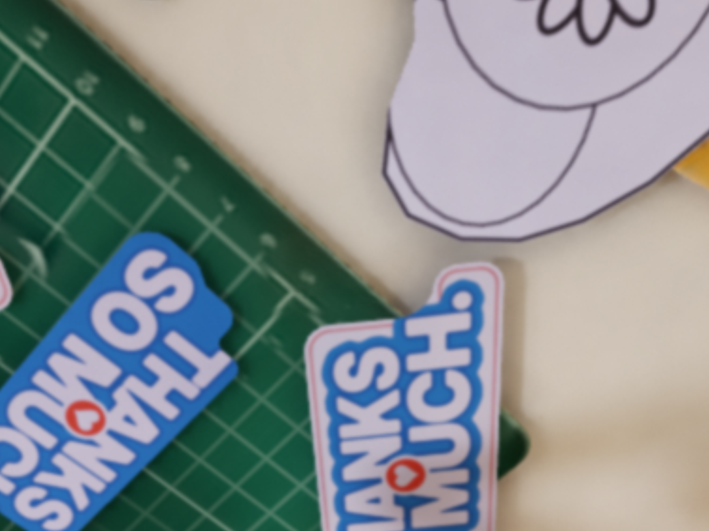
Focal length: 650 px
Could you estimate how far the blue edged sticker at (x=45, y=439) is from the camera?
126 mm
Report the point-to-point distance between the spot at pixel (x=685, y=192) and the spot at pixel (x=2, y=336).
131 mm
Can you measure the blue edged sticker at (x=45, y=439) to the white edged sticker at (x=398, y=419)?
73 mm
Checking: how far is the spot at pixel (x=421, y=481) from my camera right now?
135 mm
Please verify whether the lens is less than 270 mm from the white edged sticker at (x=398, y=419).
yep
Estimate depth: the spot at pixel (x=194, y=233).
119 mm
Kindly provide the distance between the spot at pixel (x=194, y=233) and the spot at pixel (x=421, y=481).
69 mm
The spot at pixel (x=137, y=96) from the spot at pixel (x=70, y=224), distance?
26 mm
